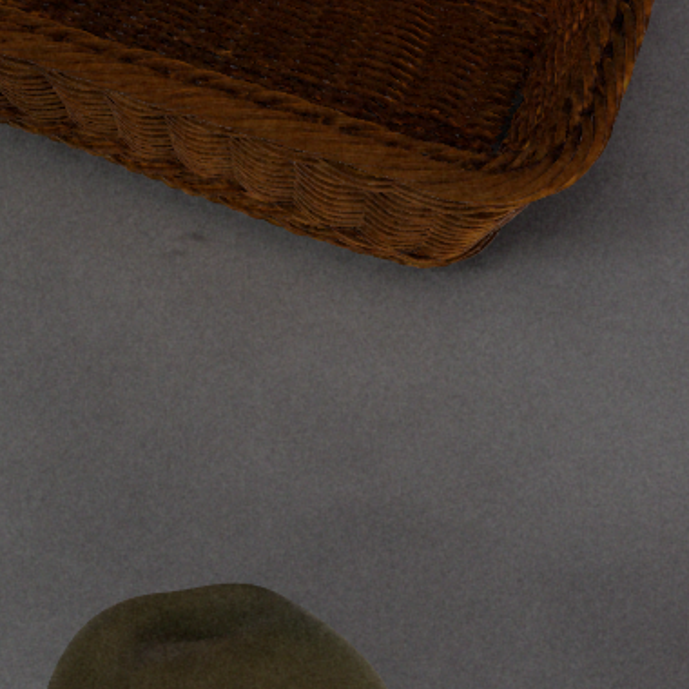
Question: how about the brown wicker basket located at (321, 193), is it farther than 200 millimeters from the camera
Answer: Yes

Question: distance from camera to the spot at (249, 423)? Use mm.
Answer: 368

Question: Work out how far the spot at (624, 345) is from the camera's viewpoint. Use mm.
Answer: 395

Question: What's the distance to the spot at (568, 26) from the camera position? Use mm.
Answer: 415

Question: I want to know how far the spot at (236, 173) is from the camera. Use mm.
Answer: 378

